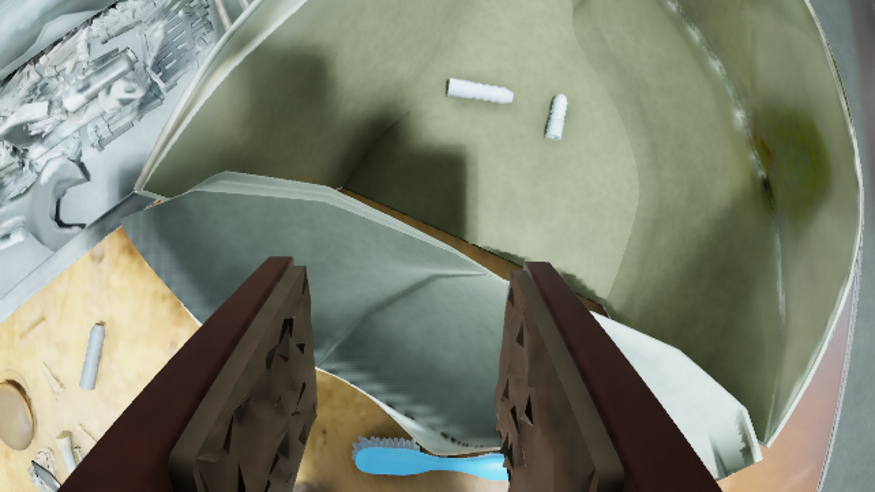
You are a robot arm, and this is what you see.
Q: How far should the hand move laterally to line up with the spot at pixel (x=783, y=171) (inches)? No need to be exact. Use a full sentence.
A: The left-right offset of the spot at pixel (x=783, y=171) with respect to the end effector is 6 inches to the right.
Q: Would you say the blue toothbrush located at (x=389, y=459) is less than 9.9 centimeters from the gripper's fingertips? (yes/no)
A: No
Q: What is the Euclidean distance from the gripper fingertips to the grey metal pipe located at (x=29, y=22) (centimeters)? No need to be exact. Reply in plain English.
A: Straight-line range from the fingertips to the grey metal pipe located at (x=29, y=22): 30 centimeters.
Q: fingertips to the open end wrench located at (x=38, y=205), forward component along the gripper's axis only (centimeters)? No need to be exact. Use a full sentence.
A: The approach depth from the fingertips to the open end wrench located at (x=38, y=205) is about 18 centimeters.
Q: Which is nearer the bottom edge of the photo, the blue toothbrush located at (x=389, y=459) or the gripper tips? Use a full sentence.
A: The blue toothbrush located at (x=389, y=459) is closer to the bottom edge than the gripper tips.
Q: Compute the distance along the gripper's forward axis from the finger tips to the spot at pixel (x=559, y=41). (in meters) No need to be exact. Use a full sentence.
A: In the pointing direction, the distance still to close between the jaws and the spot at pixel (x=559, y=41) is 0.22 meters.
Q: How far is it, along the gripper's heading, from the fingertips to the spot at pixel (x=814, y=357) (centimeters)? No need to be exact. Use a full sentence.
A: The axial distance from the jaws to the spot at pixel (x=814, y=357) is 6 centimeters.
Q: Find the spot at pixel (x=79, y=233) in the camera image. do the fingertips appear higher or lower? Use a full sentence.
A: In the camera image, the fingertips appear lower than the spot at pixel (x=79, y=233).
